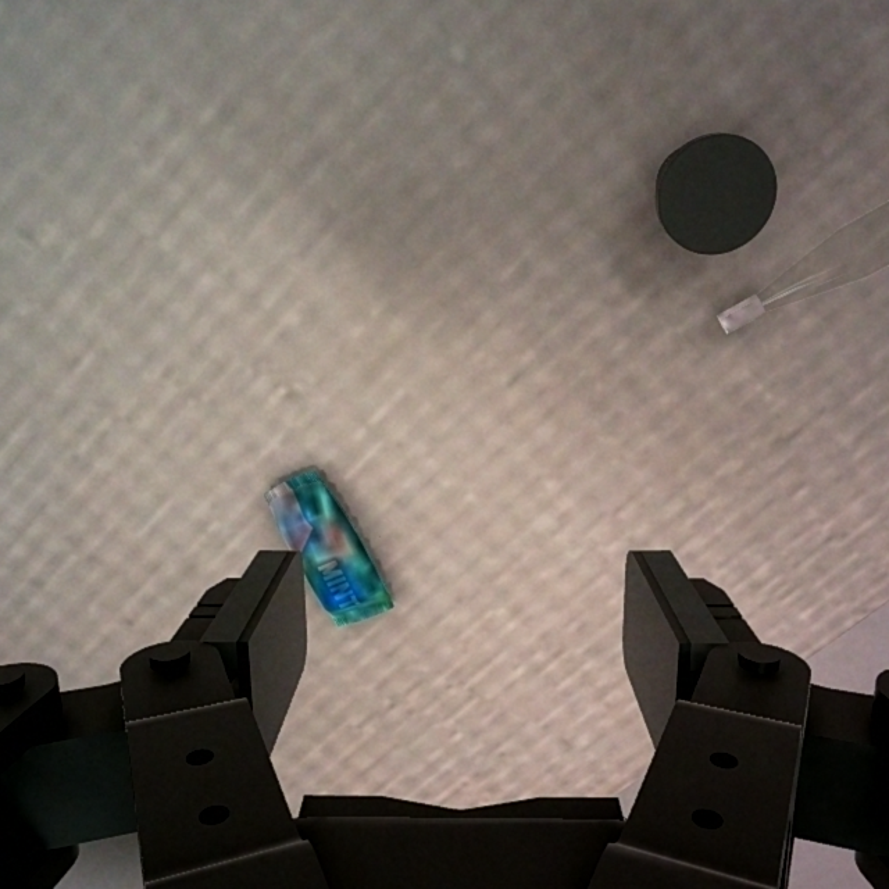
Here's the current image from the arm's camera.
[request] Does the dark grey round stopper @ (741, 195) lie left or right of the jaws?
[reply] Right
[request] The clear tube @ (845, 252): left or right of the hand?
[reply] Right
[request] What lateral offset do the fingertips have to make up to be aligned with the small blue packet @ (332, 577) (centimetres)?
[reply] 4.4 cm to the left
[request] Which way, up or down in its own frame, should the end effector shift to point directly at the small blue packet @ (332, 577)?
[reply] Down
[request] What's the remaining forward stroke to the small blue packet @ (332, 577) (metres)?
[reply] 0.136 m
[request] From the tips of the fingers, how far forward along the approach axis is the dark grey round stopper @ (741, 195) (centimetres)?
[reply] 9.8 cm
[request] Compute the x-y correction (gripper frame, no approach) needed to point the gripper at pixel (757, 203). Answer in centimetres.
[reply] 7.5 cm to the right, 6.8 cm up
